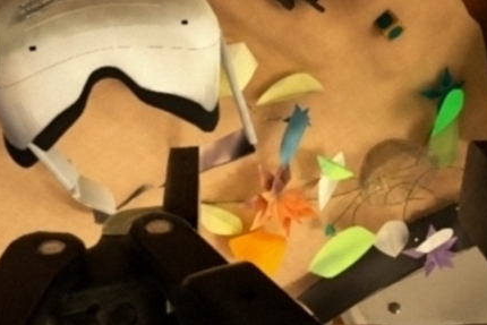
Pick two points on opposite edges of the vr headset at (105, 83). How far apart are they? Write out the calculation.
Physical size ≈ 16.3 cm
Endpoints: (2, 131), (221, 30)
Apparent size = √((221 - 2)² + (131 - 30)²) = 241 px
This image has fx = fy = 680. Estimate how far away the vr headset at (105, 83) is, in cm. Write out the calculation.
Distance = focal length × physical size / apparent size = 680 × 16.3 / 241 = 46.0 cm
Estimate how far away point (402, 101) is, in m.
0.690
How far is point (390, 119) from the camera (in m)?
0.707
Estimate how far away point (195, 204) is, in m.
0.133
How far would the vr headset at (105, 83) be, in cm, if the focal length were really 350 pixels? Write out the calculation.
Distance = focal length × physical size / apparent size = 350 × 16.3 / 241 = 23.7 cm
